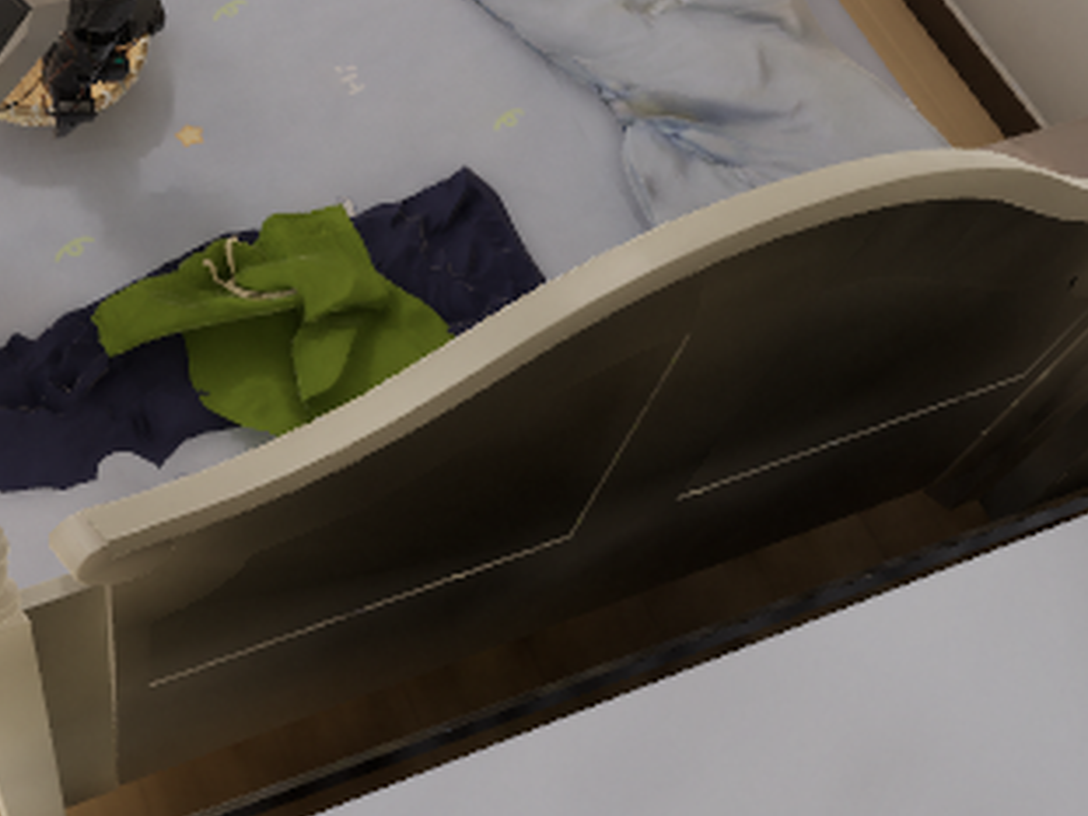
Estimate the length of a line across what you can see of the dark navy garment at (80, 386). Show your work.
Actual size: about 17.6 cm
Endpoints: (52, 323), (110, 454)
Size in pixels = sqrt((110 - 52)^2 + (454 - 323)^2) = 143 px
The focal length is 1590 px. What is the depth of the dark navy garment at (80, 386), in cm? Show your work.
Distance from the camera = focal length * actual size / size in pixels = 1590 * 17.6 / 143 = 195.7 cm
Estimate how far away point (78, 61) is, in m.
1.862
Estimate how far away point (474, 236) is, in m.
2.044
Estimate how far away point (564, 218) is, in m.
2.095
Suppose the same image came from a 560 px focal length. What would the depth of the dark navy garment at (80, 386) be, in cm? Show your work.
Distance from the camera = focal length * actual size / size in pixels = 560 * 17.6 / 143 = 68.9 cm
